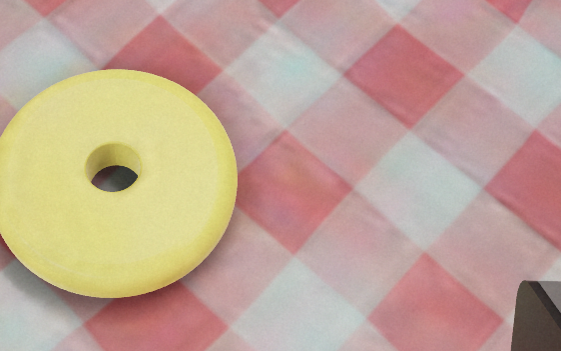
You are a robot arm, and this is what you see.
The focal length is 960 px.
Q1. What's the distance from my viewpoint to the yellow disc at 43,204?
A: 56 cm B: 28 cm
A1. B

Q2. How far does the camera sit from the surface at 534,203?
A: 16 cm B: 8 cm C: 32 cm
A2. C

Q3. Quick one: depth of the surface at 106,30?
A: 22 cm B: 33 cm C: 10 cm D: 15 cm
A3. B

